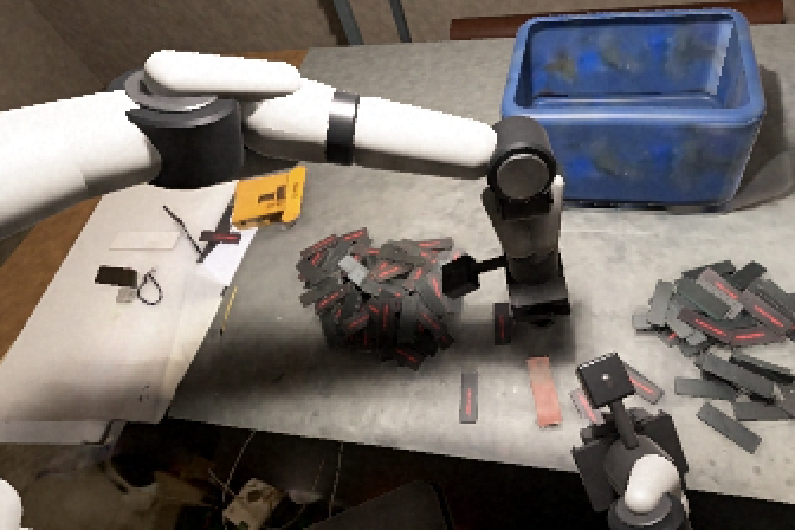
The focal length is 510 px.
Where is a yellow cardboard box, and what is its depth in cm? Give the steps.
Pixel: (263, 195)
Edge pixels: (231, 210), (302, 191)
Size in the image = √((302 − 231)² + (210 − 191)²) = 73 px
Actual size ≈ 12.2 cm
Depth = focal length × actual size ÷ size in the image = 510 × 12.2 ÷ 73 = 85.2 cm
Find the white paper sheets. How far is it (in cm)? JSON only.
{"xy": [110, 375], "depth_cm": 72.3}
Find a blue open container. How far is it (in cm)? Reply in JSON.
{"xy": [696, 72], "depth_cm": 82.0}
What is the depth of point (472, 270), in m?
0.59
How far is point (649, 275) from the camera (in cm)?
70.2
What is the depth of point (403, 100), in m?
1.03
